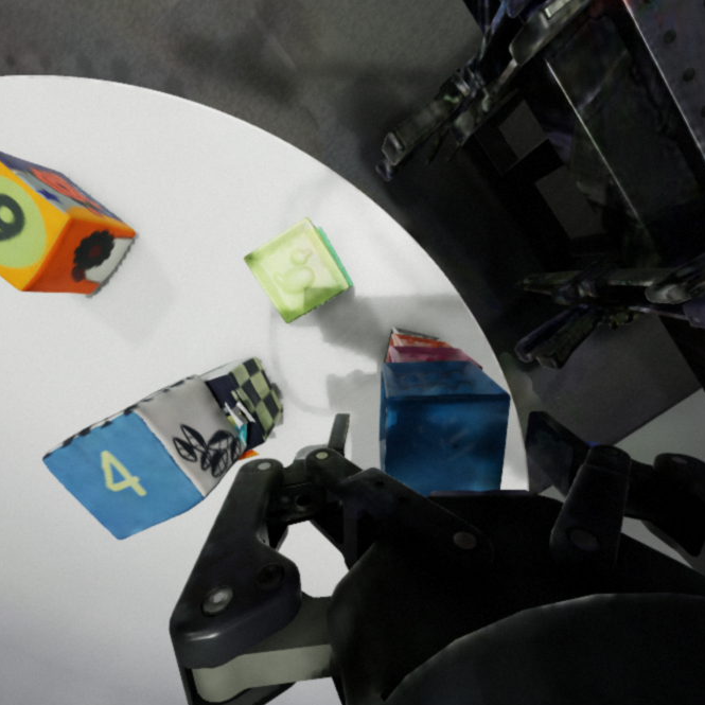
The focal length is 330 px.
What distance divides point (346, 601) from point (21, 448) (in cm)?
52.1

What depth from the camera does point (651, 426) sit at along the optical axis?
1031 millimetres

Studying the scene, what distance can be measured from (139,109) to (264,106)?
808 millimetres

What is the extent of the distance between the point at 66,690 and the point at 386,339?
0.726m

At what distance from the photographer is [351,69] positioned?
94.3cm

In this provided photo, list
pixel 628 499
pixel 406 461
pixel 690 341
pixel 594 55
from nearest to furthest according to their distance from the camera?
pixel 628 499 < pixel 406 461 < pixel 594 55 < pixel 690 341

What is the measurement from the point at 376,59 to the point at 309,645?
3.977 ft

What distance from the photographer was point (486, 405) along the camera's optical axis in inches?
5.39

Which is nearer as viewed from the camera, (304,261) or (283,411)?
(304,261)

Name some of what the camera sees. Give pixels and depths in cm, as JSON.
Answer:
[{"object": "orange plush block", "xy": [51, 228], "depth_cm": 26.8}, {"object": "yellow green block", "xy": [288, 277], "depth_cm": 24.0}, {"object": "patterned block", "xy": [249, 384], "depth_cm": 31.8}]

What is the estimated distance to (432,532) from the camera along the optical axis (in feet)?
0.224

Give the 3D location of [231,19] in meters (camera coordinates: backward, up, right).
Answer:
(-0.946, 0.869, -0.311)

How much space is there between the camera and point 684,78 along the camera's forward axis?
8.01 inches

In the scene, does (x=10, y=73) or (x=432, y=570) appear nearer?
(x=432, y=570)

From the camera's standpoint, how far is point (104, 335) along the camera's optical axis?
0.367 m

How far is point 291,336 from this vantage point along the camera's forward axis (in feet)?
1.163

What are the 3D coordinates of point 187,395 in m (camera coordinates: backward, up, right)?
(-0.255, -0.035, -0.124)

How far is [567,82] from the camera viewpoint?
0.721 ft
